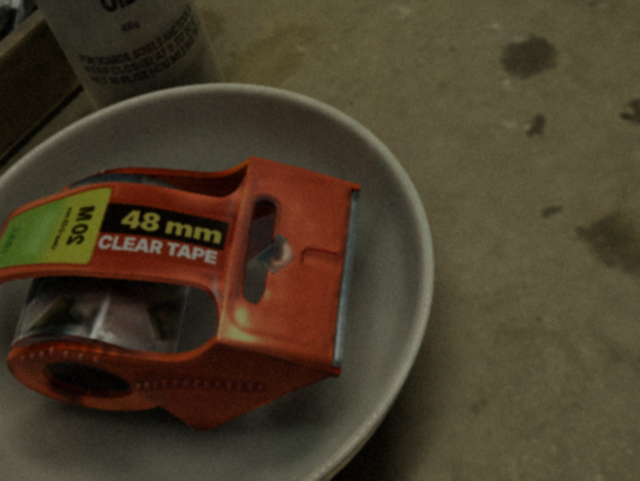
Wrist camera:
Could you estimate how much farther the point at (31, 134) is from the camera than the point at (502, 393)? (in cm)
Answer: 9.1
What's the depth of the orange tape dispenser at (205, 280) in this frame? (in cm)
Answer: 21.0
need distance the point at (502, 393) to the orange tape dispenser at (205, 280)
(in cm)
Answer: 9.8
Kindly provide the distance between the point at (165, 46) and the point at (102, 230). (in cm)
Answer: 9.2
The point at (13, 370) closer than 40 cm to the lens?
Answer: yep
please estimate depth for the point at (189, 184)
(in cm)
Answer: 24.4
